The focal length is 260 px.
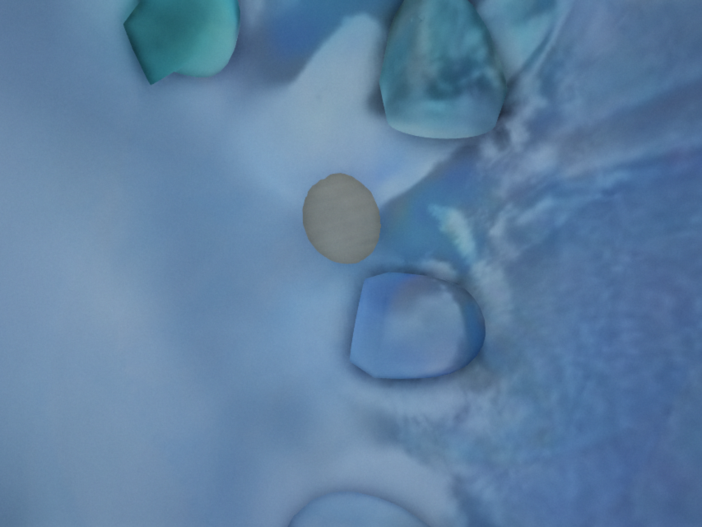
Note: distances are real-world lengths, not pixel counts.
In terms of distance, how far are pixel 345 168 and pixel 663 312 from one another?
0.347ft

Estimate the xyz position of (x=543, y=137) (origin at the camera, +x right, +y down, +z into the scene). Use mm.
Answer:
(51, -33, 71)

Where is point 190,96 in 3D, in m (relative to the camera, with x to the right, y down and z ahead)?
(-0.047, -0.049, 0.076)

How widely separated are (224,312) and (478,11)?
111mm

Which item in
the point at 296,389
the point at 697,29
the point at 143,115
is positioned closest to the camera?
the point at 697,29

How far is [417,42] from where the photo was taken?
7.3 centimetres

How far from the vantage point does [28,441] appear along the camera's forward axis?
0.034 meters

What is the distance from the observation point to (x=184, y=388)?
0.208 ft

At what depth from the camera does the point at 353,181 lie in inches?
4.74

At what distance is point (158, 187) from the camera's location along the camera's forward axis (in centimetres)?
7.2

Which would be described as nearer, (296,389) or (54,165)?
(54,165)

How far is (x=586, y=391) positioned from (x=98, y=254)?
0.110 meters

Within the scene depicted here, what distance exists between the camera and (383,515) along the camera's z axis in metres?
0.059

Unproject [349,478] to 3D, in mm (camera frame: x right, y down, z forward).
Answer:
(-1, 58, 70)

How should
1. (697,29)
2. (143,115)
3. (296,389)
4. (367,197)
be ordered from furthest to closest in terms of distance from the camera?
(367,197) > (296,389) > (143,115) > (697,29)

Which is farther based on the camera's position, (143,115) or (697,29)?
(143,115)

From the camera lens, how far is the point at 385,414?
85 mm

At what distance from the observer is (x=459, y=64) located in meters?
0.071

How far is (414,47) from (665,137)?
60mm

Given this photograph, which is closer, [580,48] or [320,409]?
[580,48]

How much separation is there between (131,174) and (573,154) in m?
0.109

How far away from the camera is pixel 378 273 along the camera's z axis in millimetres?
119

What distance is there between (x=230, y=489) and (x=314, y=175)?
109mm
